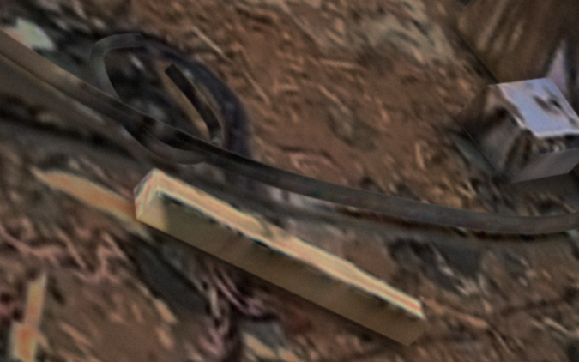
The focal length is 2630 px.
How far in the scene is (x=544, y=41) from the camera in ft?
3.85

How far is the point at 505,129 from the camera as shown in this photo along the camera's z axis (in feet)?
3.70

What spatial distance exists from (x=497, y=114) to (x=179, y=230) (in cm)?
23.6

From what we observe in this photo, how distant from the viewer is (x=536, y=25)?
1.17m

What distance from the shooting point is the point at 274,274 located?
37.68 inches

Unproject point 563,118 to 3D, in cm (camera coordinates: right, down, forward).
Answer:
(12.0, -2.7, 115.4)

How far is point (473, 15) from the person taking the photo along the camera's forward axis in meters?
1.19

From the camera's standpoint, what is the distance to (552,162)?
1143 mm

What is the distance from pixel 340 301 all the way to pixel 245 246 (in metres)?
0.05

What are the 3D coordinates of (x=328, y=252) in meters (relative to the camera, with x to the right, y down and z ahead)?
(0.015, 0.026, 0.972)

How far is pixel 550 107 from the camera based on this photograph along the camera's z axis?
1.15 meters

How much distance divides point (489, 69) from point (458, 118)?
57 mm

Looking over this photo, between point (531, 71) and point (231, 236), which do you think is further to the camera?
point (531, 71)

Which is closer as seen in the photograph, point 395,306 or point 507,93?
point 395,306

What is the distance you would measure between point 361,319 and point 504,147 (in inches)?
7.00

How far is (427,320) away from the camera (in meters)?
0.98
